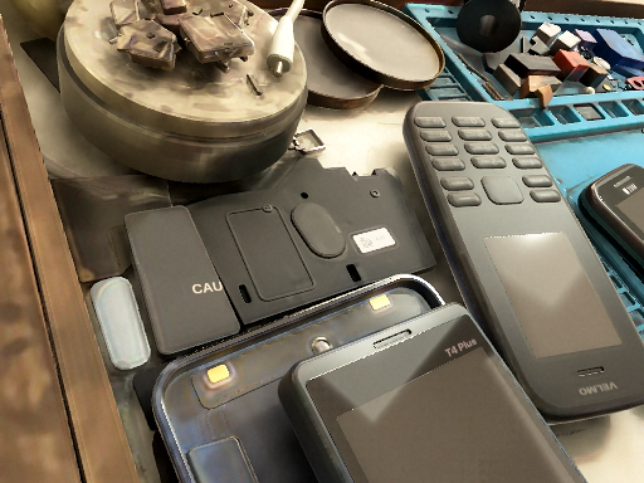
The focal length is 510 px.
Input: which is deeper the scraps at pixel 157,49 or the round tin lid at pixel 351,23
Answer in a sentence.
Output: Comparing how far the scraps at pixel 157,49 and the round tin lid at pixel 351,23 are from the camera, the farther is the round tin lid.
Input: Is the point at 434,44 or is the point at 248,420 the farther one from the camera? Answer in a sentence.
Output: Seen from the camera, of the point at 434,44 and the point at 248,420 the further one is the point at 434,44.
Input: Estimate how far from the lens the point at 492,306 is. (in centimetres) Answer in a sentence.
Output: In camera coordinates, the point at 492,306 has a depth of 13.3 centimeters.
